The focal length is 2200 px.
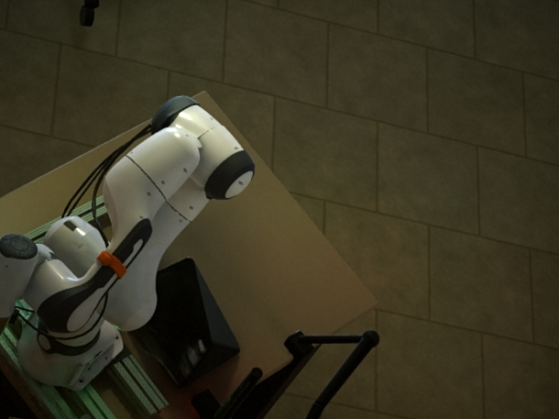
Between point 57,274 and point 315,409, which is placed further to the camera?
point 315,409

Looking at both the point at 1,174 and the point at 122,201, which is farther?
the point at 1,174

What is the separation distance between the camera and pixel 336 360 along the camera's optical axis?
5.67 meters

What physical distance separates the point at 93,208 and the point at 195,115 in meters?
0.25

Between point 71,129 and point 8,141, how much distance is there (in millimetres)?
179

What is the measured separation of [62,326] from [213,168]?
0.41 meters

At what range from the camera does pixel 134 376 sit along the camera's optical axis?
4.48 metres

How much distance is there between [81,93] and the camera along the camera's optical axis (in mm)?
5818

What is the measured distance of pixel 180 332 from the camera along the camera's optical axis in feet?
14.60

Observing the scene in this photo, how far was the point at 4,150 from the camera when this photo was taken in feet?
18.50

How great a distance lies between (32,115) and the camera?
5.73m

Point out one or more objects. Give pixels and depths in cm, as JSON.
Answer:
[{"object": "black wedge", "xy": [169, 334], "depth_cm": 448.5}]

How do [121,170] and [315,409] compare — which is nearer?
[121,170]

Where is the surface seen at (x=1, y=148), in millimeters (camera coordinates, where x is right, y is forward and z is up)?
(-712, 5640, 157)

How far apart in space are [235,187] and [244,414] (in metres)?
1.32

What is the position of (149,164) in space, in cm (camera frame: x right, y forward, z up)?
(-23.1, 392.2, 8.0)

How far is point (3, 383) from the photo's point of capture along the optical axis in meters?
5.00

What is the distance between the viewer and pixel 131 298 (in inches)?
161.96
